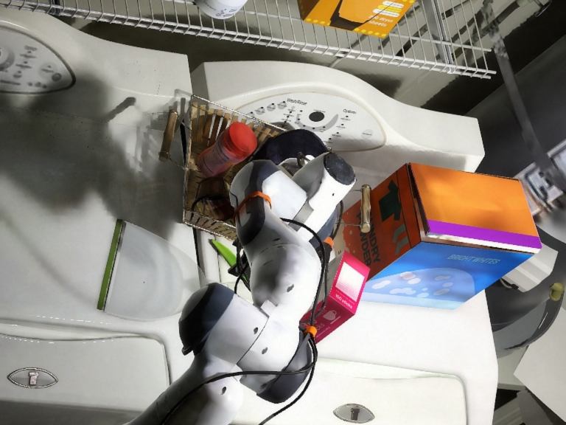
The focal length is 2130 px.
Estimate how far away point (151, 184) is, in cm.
406.7
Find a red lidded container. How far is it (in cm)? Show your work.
Pixel: (234, 139)
Endpoints: (204, 175), (250, 129)
Size in the image = sqrt((250 - 204)^2 + (175 - 129)^2) = 65 px
Actual size: about 13.2 cm
Distance = focal length * actual size / size in the image = 2130 * 13.2 / 65 = 432.6 cm
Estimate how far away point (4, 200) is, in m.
3.874
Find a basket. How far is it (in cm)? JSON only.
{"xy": [166, 138], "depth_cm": 394.9}
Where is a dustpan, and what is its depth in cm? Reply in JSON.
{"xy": [137, 282], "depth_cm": 394.8}
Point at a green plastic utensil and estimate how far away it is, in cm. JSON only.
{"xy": [220, 248], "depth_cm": 406.4}
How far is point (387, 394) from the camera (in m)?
4.193
